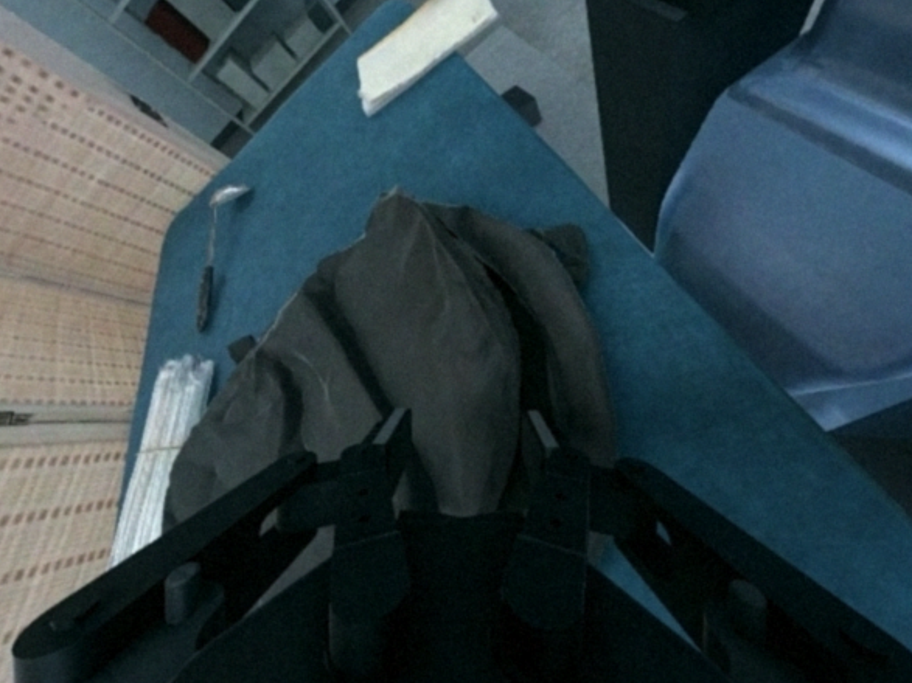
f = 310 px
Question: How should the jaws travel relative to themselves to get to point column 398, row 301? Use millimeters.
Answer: Left: 57 mm, up: 57 mm, forward: 109 mm.

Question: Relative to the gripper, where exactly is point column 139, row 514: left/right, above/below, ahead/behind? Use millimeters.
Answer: Left: 331 mm, down: 158 mm, forward: 151 mm.

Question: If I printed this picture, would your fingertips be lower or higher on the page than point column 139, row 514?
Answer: Higher.

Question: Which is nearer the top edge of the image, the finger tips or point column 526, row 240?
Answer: Point column 526, row 240.

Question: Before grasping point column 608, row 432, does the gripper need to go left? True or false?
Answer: False.

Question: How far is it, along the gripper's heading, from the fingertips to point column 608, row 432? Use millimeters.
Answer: 14 mm.

